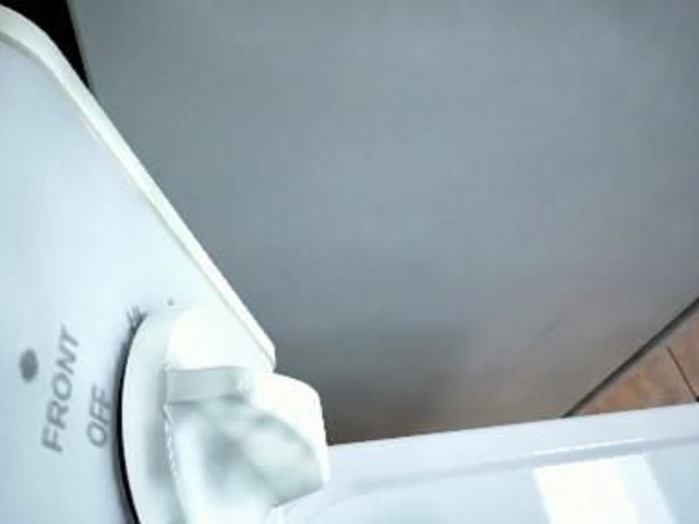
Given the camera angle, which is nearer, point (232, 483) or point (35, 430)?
point (35, 430)

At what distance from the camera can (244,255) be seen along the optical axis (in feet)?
1.646

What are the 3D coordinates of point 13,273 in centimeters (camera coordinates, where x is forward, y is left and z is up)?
(7.4, 4.4, -0.2)

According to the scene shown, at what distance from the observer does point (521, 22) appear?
0.352 meters

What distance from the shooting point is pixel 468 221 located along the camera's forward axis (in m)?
0.511

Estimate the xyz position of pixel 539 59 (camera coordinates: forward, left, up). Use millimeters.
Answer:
(377, -131, 140)

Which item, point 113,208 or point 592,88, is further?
point 592,88

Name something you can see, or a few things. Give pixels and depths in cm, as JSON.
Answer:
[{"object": "stove knob", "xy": [233, 428], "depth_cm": 9.6}]

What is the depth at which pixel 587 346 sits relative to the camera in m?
0.794

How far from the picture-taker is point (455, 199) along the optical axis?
1.585 ft

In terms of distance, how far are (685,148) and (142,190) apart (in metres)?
0.498

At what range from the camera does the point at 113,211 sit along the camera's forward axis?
0.105 meters

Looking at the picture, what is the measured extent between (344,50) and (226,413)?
304 millimetres

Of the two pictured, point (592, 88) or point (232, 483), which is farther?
point (592, 88)

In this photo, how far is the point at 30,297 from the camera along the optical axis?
7.6 cm

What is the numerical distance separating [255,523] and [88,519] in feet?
0.140

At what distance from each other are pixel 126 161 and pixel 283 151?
0.303m

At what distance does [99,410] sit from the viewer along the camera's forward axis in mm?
85
